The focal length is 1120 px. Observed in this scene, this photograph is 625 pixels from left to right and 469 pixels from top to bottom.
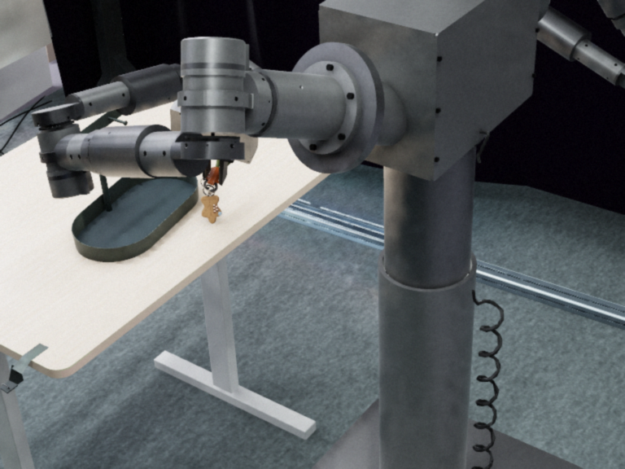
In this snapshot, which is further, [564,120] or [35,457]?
[564,120]

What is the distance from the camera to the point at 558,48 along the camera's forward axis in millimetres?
1943

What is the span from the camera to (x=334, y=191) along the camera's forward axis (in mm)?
3585

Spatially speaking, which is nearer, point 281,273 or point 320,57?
point 320,57

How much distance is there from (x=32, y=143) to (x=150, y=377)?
0.771 m

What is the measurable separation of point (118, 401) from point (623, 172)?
1.535 meters

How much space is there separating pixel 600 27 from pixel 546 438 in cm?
112.6

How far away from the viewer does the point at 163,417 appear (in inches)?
108.30

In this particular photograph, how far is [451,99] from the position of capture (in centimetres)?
146.8

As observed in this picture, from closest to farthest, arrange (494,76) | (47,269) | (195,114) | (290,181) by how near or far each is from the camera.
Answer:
(195,114) → (494,76) → (47,269) → (290,181)

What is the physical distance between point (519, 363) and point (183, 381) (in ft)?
2.819

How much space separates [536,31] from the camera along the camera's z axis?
1.628 meters

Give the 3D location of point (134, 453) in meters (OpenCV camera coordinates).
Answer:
(-0.420, 0.516, 2.653)

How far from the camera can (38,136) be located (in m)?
1.547

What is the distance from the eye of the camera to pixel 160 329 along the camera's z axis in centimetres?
303.4

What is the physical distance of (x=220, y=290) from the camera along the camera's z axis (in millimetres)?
2590

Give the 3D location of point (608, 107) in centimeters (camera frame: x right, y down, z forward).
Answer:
(82.2, -35.4, 312.3)
